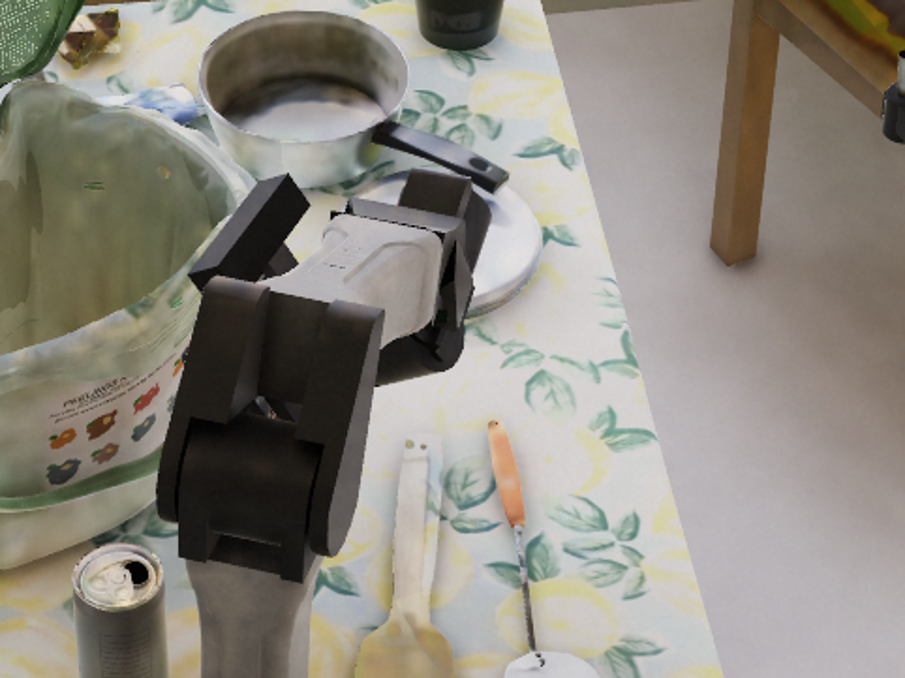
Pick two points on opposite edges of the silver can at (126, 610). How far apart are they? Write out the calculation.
Physical span ≈ 5.7 cm
Endpoints: (73, 613), (167, 609)
Span in pixels = sqrt((167 - 73)^2 + (613 - 609)^2) = 94 px
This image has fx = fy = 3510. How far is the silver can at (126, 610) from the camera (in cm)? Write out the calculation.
Depth = focal length * physical span / span in pixels = 3510 * 5.7 / 94 = 212.8 cm
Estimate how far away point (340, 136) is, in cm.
271.3
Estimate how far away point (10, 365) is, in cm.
220.1
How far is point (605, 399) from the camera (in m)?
2.51
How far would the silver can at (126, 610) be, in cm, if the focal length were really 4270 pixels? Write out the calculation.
Depth = focal length * physical span / span in pixels = 4270 * 5.7 / 94 = 258.9 cm
